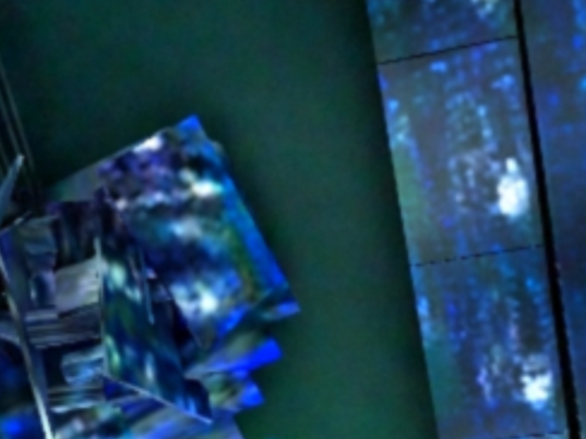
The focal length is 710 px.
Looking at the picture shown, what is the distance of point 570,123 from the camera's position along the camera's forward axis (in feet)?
0.448

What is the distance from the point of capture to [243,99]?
16.0cm

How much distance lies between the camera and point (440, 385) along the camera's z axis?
146 mm

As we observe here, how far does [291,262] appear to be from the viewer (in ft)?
0.533

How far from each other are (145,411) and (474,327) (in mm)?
72

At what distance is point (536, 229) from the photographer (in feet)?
0.457

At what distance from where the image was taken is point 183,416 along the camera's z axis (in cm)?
15.3

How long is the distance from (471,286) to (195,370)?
0.197ft

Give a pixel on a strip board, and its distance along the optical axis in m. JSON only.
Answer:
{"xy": [462, 176], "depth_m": 0.141}

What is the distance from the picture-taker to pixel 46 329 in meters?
0.134

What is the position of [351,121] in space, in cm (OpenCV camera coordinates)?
(1.3, -2.0, 15.7)

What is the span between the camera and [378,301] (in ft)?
0.525

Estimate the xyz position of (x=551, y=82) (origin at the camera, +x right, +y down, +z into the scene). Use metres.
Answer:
(0.050, -0.026, 0.136)
